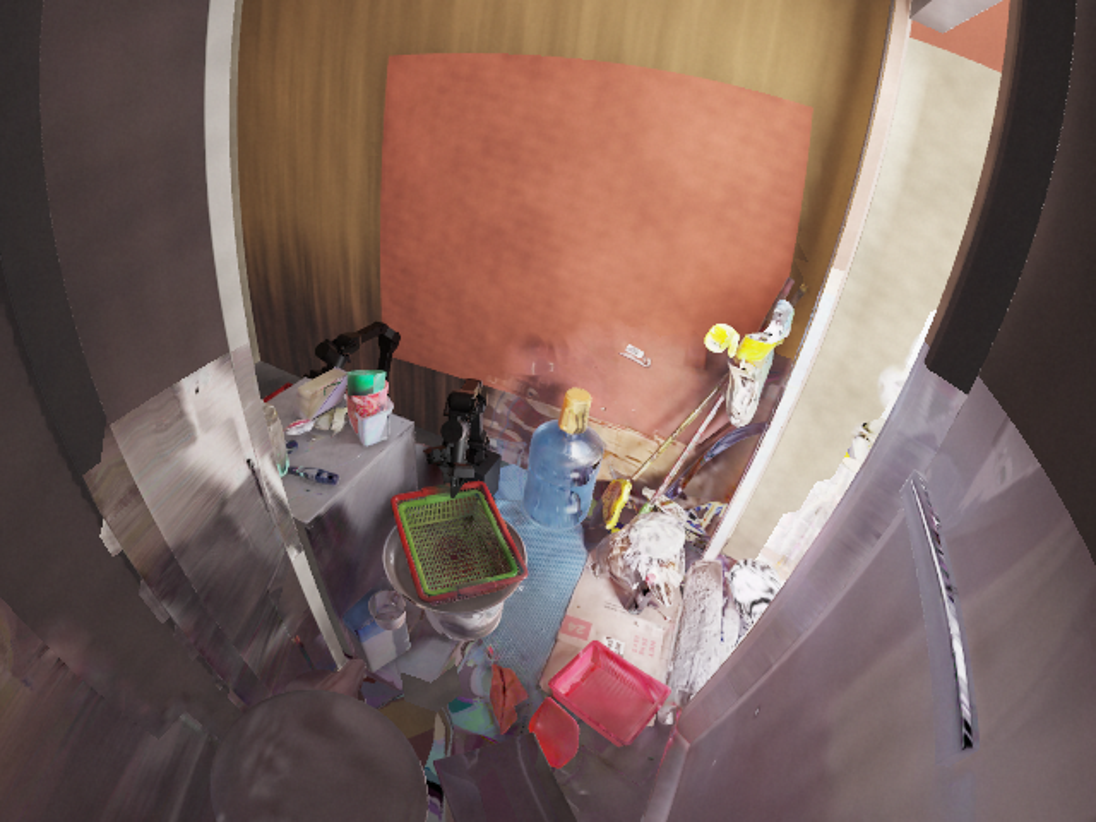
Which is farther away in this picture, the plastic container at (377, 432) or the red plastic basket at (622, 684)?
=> the red plastic basket
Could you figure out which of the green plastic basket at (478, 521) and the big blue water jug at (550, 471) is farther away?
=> the big blue water jug
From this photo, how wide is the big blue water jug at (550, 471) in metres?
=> 0.24m
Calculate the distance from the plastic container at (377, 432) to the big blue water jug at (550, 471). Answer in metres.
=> 0.68m
